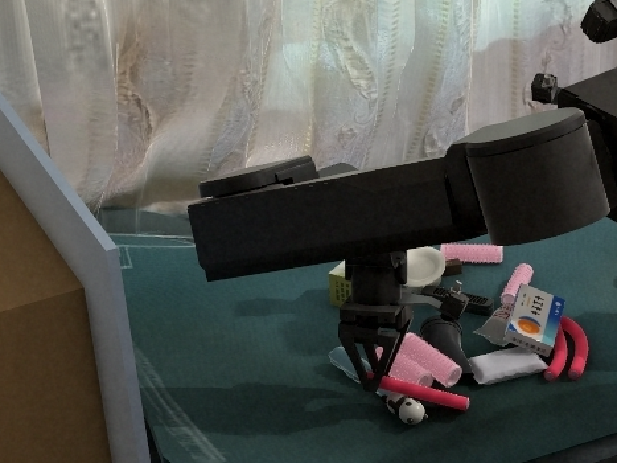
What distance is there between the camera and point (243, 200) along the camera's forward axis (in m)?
2.916

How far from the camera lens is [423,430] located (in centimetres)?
321.7

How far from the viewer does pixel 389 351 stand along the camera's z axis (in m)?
3.200

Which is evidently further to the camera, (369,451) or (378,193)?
(369,451)

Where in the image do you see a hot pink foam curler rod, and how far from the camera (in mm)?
(451, 397), 3227 mm

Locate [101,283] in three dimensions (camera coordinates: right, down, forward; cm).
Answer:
(-20.6, 5.2, 281.7)

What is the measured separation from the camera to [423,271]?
137.09 inches

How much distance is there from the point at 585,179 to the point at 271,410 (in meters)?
0.675

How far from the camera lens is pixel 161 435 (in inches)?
126.41

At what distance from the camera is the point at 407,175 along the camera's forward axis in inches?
110.56

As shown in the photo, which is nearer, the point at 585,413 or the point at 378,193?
the point at 378,193

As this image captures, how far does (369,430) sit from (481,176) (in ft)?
1.874

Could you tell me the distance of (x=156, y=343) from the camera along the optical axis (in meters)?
3.406

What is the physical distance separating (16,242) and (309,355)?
51.3 centimetres

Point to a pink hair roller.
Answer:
[427,360]

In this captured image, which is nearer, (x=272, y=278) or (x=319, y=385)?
(x=319, y=385)

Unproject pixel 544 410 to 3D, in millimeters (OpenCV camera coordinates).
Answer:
(270, 204, 3239)

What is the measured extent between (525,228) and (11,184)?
660 mm

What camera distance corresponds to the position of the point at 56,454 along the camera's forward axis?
9.746 ft
